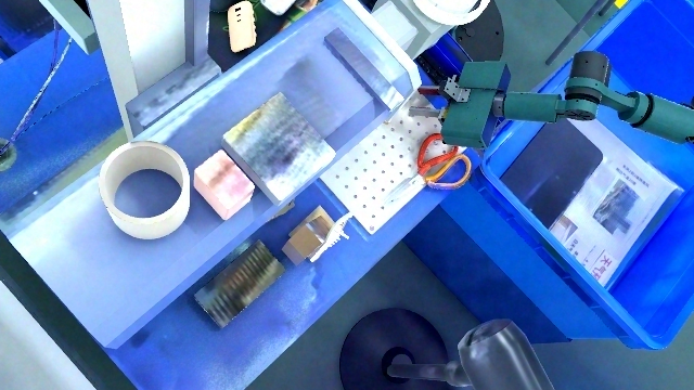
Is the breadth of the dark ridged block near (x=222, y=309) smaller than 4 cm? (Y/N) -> N
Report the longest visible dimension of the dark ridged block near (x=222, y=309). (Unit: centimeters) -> 13.9 cm
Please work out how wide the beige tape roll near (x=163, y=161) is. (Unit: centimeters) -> 8.3 cm
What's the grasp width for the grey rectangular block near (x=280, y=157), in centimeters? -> 8.9 cm
